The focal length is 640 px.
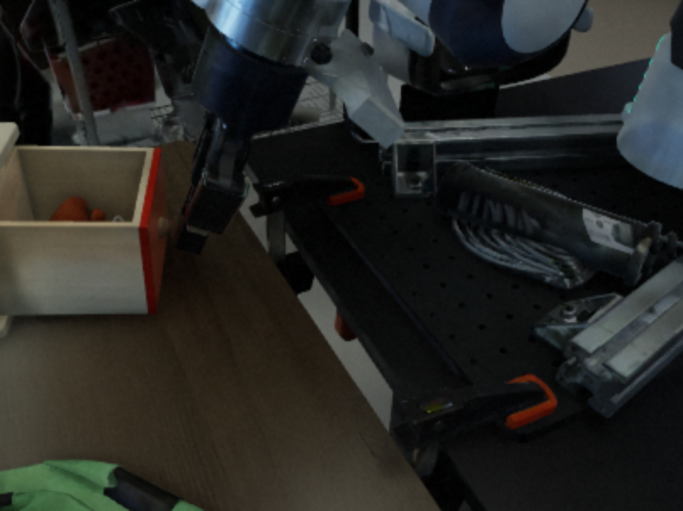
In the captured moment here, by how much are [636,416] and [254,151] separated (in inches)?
17.49

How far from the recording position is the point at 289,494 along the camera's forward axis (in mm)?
389

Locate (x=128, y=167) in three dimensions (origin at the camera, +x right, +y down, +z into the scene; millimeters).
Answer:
(-182, -75, 537)

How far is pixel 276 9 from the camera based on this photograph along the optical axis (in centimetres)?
38.0

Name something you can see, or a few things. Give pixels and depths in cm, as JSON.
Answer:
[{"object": "open drawer", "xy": [114, 280], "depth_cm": 47.7}]

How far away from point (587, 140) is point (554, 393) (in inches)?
11.78

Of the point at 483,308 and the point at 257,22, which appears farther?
the point at 483,308

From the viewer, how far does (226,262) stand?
1.825 feet

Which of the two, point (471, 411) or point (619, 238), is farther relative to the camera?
point (619, 238)

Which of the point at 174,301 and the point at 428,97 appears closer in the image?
the point at 174,301

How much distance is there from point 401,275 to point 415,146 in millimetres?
147

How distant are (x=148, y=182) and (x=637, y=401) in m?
0.385

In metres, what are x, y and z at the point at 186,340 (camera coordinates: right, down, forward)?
(-0.119, 0.065, 0.484)

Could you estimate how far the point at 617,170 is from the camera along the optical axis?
2.126 feet

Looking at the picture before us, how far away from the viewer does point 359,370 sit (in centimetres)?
139.7

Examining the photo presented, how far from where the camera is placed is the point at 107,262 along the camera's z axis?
46.5 centimetres

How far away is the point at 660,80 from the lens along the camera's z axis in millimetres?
529

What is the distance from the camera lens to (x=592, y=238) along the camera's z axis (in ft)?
1.625
